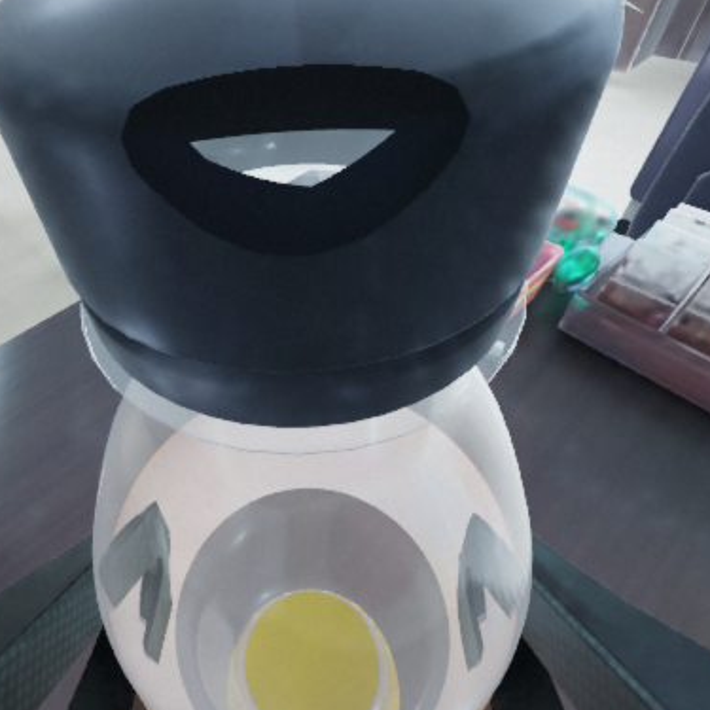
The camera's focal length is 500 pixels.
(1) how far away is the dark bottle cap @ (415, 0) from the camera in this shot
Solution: 1.8 centimeters
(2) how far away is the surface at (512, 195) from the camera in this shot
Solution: 2.0 centimeters
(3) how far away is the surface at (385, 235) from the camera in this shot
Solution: 1.8 centimeters
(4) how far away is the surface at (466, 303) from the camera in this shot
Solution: 2.3 centimeters
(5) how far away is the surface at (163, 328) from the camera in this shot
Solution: 2.1 centimeters
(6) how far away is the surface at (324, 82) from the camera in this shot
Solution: 1.9 centimeters
